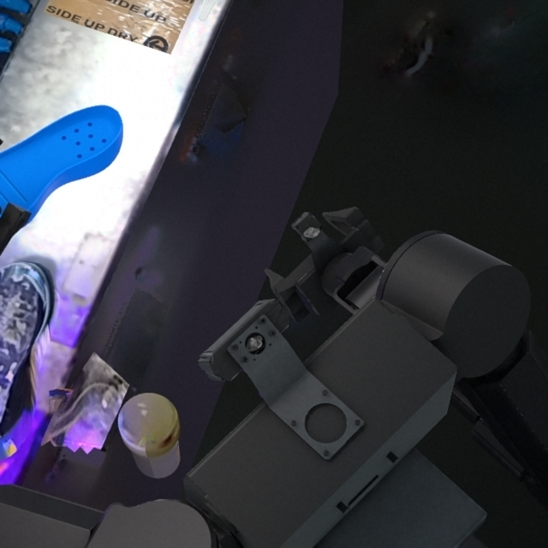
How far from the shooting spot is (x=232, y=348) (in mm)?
1734

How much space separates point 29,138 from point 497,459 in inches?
26.24

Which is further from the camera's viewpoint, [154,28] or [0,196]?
[154,28]

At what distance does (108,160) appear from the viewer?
2229mm

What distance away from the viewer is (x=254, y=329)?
1.75 metres

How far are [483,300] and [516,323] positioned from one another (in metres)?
0.06

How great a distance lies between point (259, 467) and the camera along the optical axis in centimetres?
174.2

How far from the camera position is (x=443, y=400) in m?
1.83

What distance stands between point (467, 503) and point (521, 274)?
0.23 metres

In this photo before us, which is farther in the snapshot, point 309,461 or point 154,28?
point 154,28

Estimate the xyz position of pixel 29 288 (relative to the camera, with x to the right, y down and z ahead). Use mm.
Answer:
(-298, 18, 2280)

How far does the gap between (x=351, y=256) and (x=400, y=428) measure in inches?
19.88

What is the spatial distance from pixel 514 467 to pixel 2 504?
0.61m

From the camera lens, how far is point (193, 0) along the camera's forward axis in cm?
245.6

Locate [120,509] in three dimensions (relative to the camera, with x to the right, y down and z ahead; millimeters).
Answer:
(-144, 221, 1756)

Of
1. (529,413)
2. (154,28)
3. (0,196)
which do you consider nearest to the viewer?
(529,413)

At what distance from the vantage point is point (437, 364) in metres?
1.78

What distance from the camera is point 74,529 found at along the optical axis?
177.0 cm

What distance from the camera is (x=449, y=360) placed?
1.79 metres

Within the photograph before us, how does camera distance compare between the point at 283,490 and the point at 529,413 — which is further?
the point at 529,413

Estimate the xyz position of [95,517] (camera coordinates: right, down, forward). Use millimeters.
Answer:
(-170, 232, 1779)

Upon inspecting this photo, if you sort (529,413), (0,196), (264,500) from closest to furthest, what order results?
1. (264,500)
2. (529,413)
3. (0,196)

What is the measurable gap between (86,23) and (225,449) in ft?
2.86
